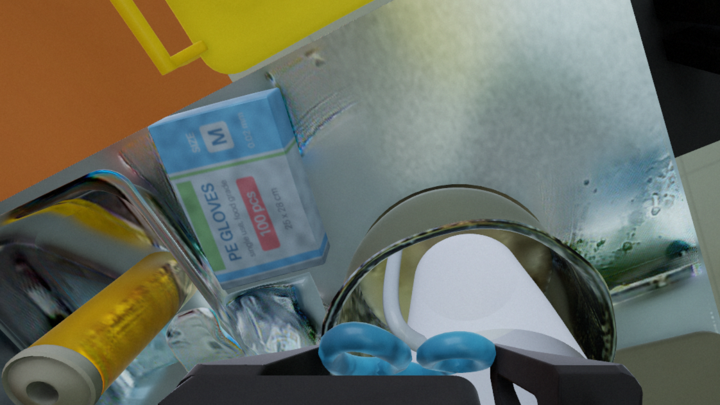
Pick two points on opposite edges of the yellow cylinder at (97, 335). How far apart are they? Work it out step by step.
True size ≈ 6.2 cm
Opposite edges: (77, 309), (124, 370)
Size in the image = √((124 − 77)² + (370 − 309)²) = 77 px
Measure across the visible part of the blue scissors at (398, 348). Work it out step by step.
True size ≈ 6.2 cm
Opposite edges: (319, 348), (495, 348)
Size in the image = 495 − 319 = 176 px
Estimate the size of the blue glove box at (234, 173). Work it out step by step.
True size ≈ 16.9 cm
Opposite edges: (212, 103), (268, 278)
Size in the image = √((268 − 212)² + (278 − 103)²) = 184 px
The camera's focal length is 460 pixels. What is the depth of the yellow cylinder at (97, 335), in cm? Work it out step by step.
Depth = focal length × true size / size in the image = 460 × 6.2 / 77 = 37.0 cm
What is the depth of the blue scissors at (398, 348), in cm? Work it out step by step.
Depth = focal length × true size / size in the image = 460 × 6.2 / 176 = 16.2 cm
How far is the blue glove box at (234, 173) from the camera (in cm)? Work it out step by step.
Depth = focal length × true size / size in the image = 460 × 16.9 / 184 = 42.2 cm
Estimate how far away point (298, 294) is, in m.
0.44
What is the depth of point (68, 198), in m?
0.43
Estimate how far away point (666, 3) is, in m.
0.91
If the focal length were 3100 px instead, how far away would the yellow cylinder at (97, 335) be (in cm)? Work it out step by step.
Depth = focal length × true size / size in the image = 3100 × 6.2 / 77 = 249.6 cm
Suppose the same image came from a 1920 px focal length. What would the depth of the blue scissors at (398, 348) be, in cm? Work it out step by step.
Depth = focal length × true size / size in the image = 1920 × 6.2 / 176 = 67.6 cm
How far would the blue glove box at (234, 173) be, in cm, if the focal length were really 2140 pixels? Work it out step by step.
Depth = focal length × true size / size in the image = 2140 × 16.9 / 184 = 196.6 cm
